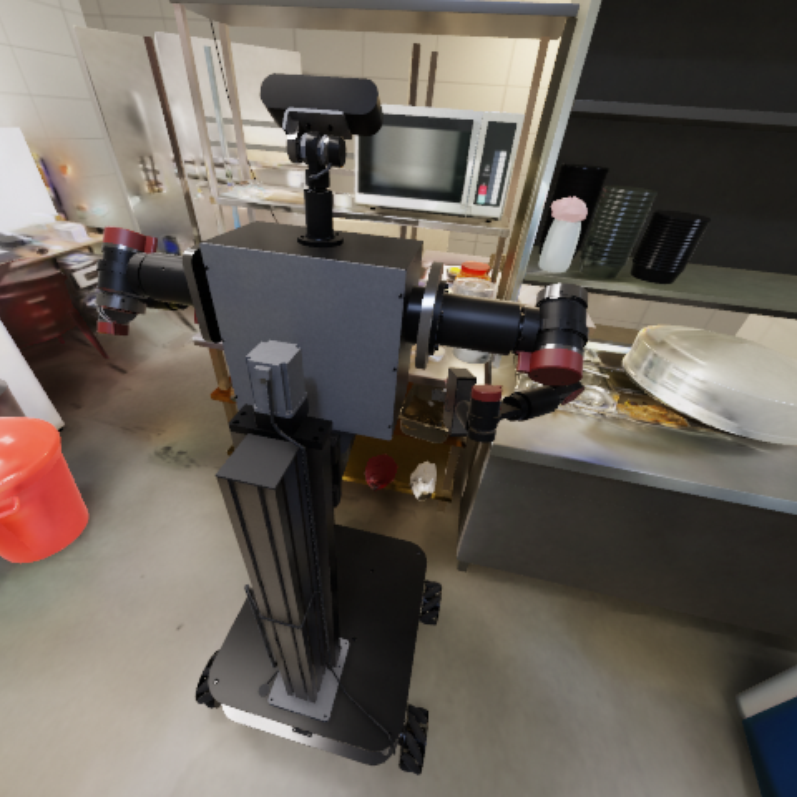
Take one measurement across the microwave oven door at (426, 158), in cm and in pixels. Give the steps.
Physical size ~ 39.7 cm
Opposite edges: (355, 151), (474, 164)
Size in pixels = sqrt((474 - 355)**2 + (164 - 151)**2) = 120 px
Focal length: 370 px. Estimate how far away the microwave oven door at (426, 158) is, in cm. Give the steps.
Distance from the camera = focal length * physical size / size in pixels = 370 * 39.7 / 120 = 122.4 cm
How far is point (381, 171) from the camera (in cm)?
124.0
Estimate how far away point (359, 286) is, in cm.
49.3
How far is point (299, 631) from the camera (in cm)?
69.9
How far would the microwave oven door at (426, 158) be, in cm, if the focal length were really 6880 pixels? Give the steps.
Distance from the camera = focal length * physical size / size in pixels = 6880 * 39.7 / 120 = 2276.1 cm
